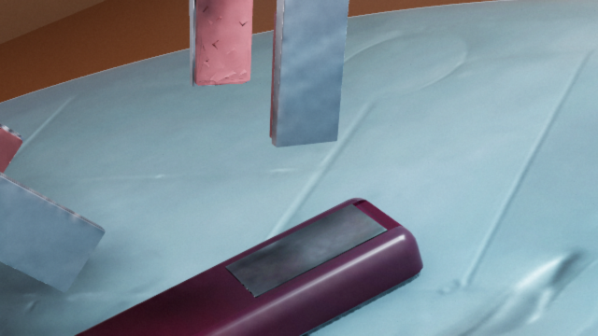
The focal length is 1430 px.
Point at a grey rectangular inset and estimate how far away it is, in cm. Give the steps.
Location: (270, 267)
Edges: (240, 282), (370, 217)
Size in pixels = √((370 - 240)² + (282 - 217)²) = 145 px
Physical size ≈ 5.5 cm
Depth = focal length × physical size / size in pixels = 1430 × 5.5 / 145 = 54.2 cm
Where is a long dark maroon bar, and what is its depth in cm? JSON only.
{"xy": [185, 312], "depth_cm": 50.9}
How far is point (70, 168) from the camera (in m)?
0.692
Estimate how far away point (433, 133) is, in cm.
61.7
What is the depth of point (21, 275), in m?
0.609
